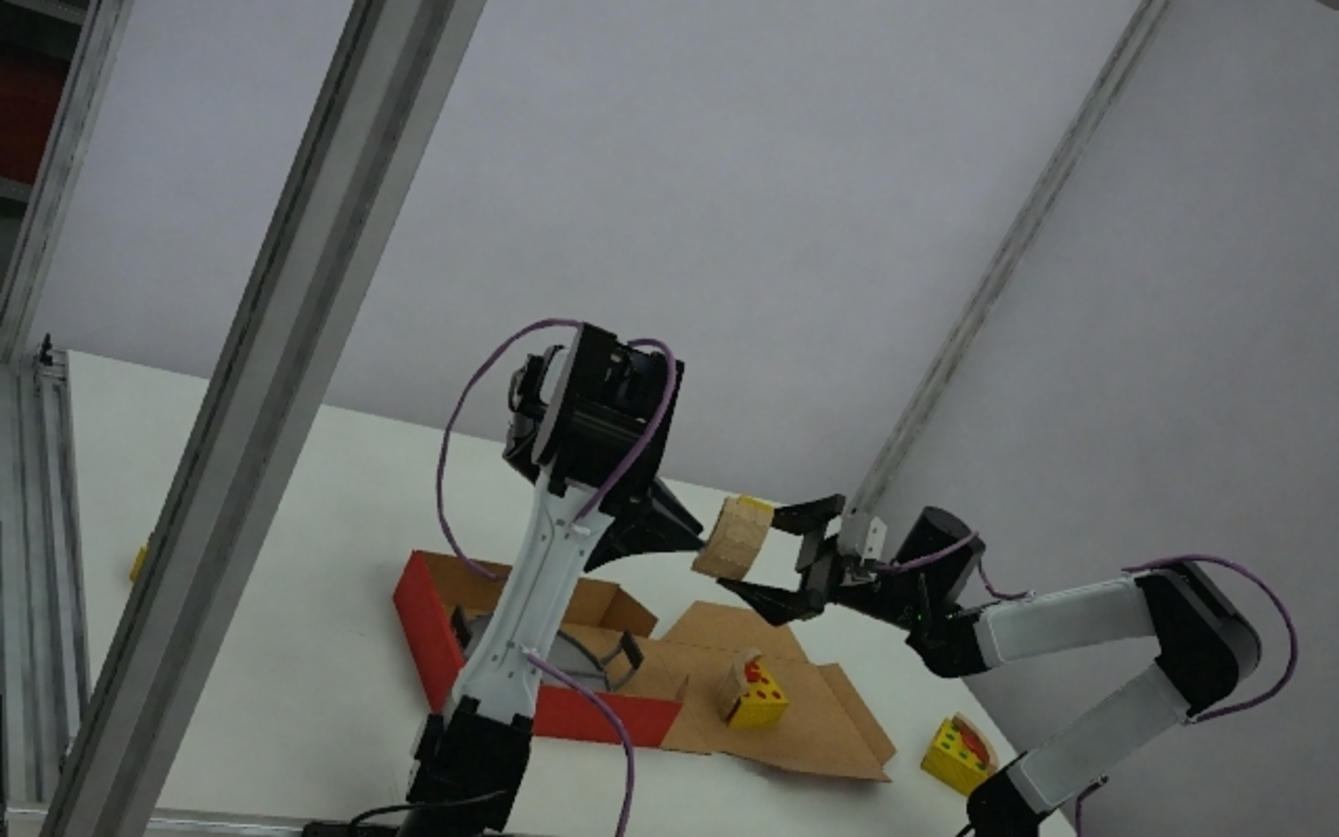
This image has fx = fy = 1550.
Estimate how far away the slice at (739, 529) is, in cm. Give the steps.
Physical span: about 9.3 cm
Edges: (715, 578), (754, 500)
Apparent span = sqrt((754 - 715)^2 + (578 - 500)^2) = 87 px
Depth = focal length * physical span / apparent span = 1550 * 9.3 / 87 = 165.7 cm
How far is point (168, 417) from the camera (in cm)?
170.4
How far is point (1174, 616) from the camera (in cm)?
139.6
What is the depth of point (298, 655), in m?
1.44
